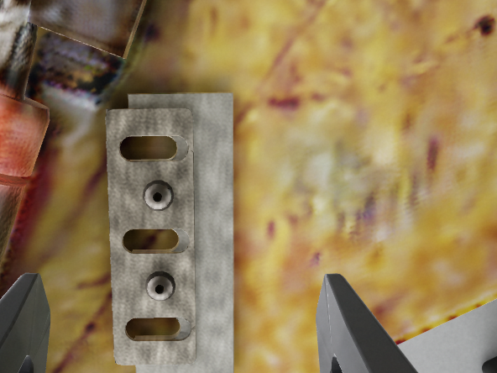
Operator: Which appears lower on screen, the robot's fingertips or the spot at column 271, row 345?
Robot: The spot at column 271, row 345
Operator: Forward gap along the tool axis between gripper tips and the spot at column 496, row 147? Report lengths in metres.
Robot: Around 0.060 metres
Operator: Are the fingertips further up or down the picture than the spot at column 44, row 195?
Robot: Down
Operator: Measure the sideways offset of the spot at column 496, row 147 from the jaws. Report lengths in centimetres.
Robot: 8.7 centimetres to the right
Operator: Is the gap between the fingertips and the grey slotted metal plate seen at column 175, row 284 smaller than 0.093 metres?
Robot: Yes
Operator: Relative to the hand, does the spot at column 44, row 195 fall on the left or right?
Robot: Left
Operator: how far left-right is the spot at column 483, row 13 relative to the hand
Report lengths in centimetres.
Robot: 8.1 centimetres to the right
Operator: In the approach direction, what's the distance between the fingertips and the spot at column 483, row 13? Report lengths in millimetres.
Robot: Around 81 millimetres
